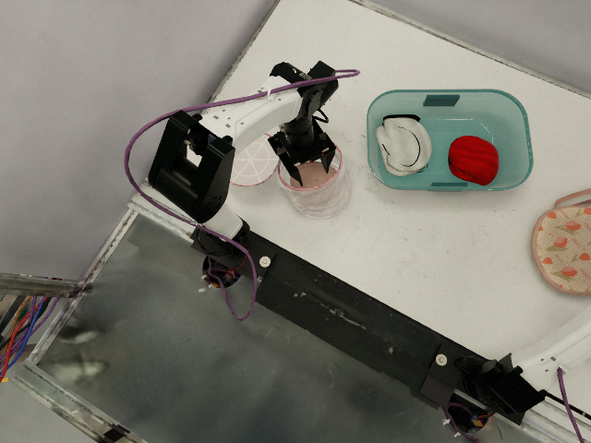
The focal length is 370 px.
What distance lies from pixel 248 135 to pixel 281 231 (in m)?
0.404

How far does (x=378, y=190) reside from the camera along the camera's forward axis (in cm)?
90.5

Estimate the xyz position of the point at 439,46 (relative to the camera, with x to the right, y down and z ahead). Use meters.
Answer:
(0.386, -0.470, 0.991)

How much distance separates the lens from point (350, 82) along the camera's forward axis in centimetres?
97.9

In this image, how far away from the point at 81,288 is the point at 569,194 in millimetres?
1189

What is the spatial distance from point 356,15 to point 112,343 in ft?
3.468

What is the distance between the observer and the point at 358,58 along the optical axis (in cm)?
99.5

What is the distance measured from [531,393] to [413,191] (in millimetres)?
470

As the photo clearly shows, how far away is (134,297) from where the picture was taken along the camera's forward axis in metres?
0.873

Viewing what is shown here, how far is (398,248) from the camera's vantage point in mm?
869

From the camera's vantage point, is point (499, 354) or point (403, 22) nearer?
point (499, 354)

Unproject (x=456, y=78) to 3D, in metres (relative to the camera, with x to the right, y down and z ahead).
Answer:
(0.422, -0.373, 0.966)

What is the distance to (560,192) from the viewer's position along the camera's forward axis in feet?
2.891

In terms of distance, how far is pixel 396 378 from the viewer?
0.800 metres

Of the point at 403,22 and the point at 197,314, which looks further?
the point at 403,22

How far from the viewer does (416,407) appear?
2.583 feet

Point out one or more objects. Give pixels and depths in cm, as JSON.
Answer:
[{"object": "bright red bra", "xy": [466, 153], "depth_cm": 87.4}, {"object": "white folded bra", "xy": [410, 144], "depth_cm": 88.0}, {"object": "teal plastic bin", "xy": [500, 107], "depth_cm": 88.2}]
